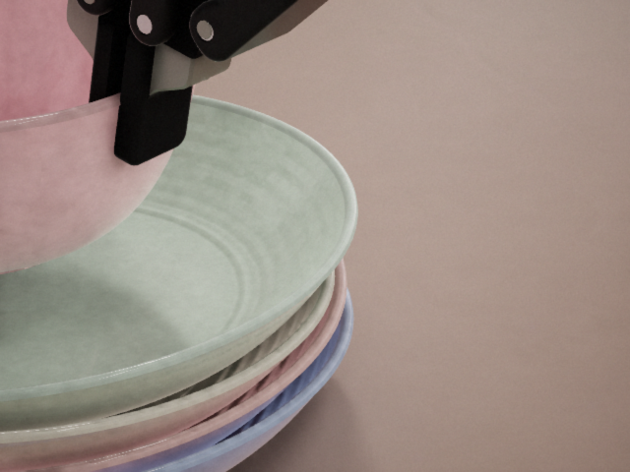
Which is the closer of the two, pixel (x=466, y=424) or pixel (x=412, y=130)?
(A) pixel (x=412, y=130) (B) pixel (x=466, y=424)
(B) pixel (x=466, y=424)
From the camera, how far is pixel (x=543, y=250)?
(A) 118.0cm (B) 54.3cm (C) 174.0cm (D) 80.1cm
(D) 80.1cm
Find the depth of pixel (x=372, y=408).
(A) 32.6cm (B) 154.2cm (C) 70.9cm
(C) 70.9cm
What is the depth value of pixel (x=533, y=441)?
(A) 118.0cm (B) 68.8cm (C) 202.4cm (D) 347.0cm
(B) 68.8cm
